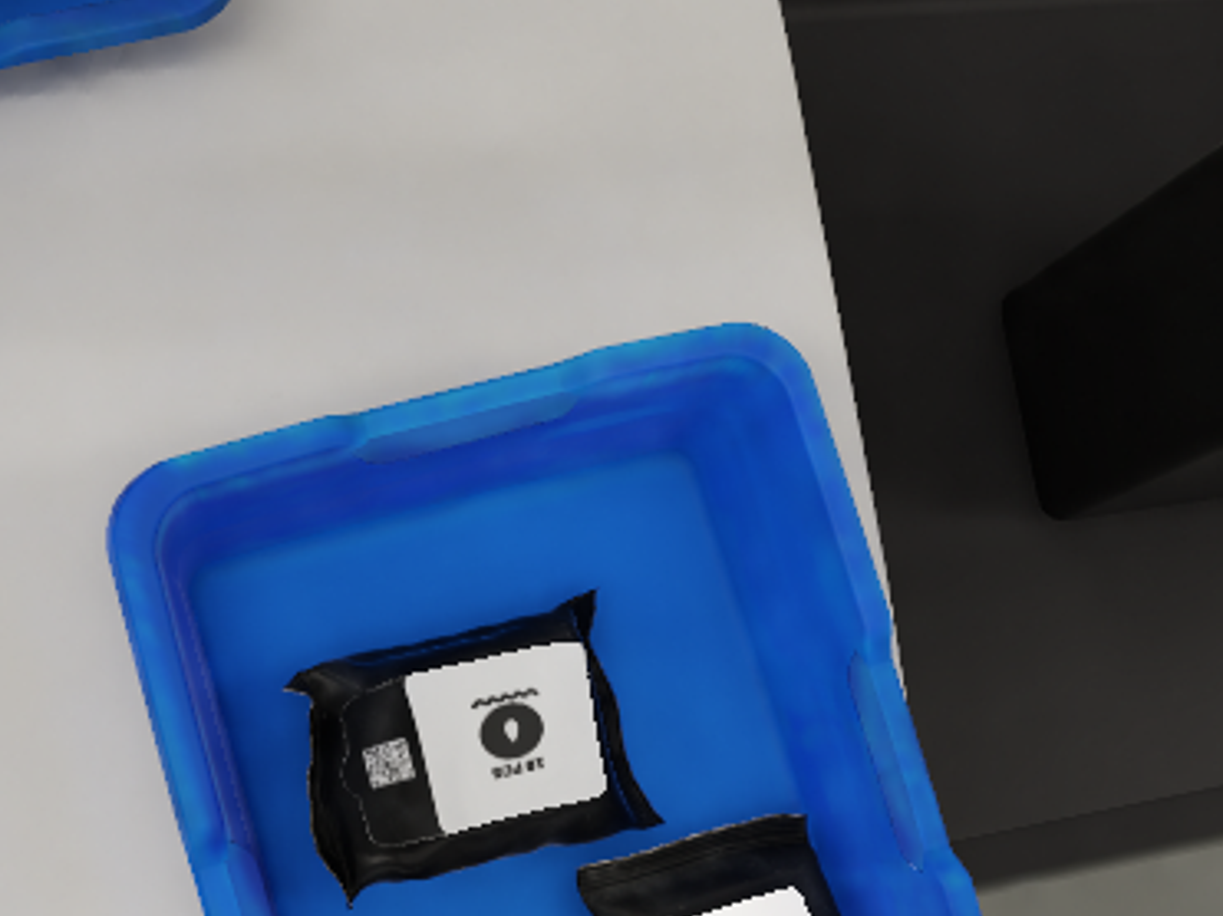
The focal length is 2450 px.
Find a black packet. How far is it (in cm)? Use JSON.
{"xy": [453, 789], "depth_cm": 81.2}
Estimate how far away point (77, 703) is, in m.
0.816
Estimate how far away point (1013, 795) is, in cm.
146.7
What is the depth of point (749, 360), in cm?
84.3
